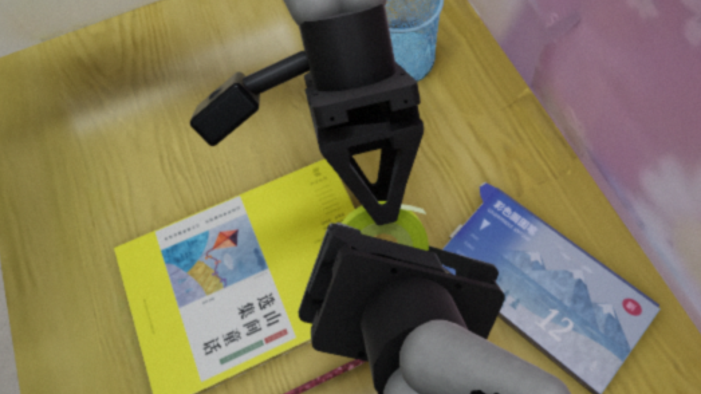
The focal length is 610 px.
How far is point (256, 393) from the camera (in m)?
0.556
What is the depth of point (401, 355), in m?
0.298
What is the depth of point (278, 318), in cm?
57.6
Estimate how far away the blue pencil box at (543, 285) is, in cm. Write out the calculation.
Actual size ≈ 10.5 cm
Edges: (513, 328), (574, 242)
Size in the image = √((574 − 513)² + (328 − 242)²) = 105 px
Depth = focal length × actual size ÷ size in the image = 610 × 10.5 ÷ 105 = 61.0 cm
